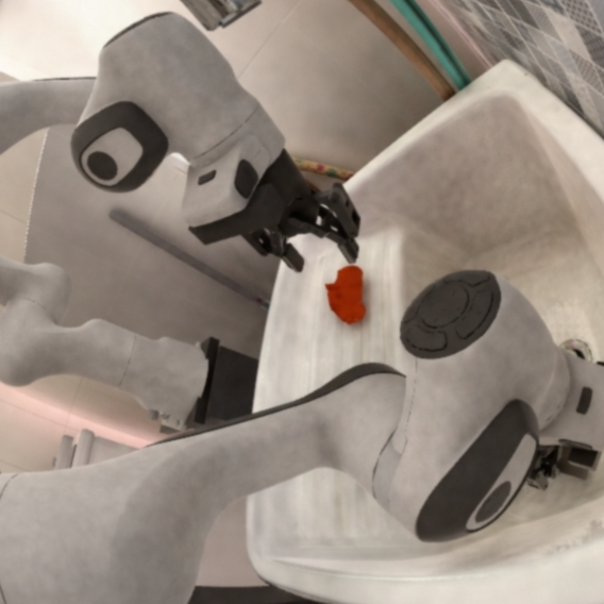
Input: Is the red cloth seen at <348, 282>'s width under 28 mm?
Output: no
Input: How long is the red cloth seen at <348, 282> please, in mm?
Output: about 79 mm
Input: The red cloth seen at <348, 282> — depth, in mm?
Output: about 474 mm
